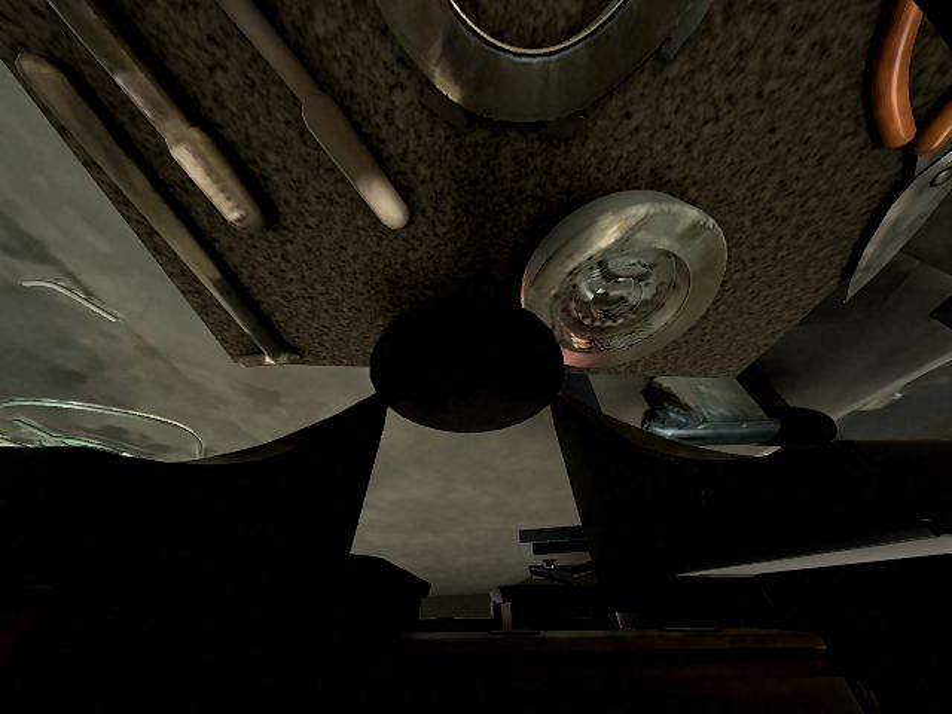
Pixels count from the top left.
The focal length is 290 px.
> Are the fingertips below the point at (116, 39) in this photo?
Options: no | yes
yes
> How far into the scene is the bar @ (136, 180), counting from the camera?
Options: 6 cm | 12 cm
12 cm
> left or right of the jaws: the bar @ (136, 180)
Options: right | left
left
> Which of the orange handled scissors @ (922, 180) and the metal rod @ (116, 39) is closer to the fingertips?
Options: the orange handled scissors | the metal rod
the metal rod
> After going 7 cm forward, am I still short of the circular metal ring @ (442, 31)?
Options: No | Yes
No
